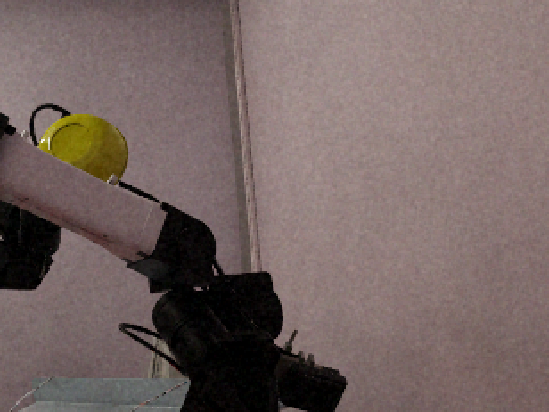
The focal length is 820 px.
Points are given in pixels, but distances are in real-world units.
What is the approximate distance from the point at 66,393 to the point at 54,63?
81.9cm

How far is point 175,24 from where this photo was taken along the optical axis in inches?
70.83

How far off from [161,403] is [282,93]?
2.269 ft

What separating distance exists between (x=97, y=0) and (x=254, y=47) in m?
0.369

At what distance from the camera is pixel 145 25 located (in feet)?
5.837

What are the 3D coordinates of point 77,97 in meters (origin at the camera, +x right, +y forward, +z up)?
(-0.420, 1.709, 0.232)

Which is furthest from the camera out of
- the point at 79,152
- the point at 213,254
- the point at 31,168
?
the point at 79,152

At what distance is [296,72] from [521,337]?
29.20 inches

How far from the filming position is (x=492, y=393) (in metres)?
0.885

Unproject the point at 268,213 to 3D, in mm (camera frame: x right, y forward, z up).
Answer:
(-15, 1656, -14)

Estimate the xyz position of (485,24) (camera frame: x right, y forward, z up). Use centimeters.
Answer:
(21.2, 86.4, 18.5)

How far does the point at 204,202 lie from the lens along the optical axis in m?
1.742

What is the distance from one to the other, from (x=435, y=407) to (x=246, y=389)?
1.148 ft

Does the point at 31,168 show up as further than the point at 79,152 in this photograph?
No

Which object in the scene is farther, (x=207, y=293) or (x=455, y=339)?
(x=455, y=339)

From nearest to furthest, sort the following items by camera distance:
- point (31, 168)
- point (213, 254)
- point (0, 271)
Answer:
point (31, 168) < point (213, 254) < point (0, 271)

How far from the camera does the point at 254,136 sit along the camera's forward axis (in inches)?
68.37

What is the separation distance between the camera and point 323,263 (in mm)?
1357

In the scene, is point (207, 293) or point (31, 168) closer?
point (31, 168)

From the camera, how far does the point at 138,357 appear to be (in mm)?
1646

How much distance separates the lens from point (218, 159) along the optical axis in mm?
1768

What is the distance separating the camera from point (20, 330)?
1592 millimetres

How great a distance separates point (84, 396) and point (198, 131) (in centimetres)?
77.6
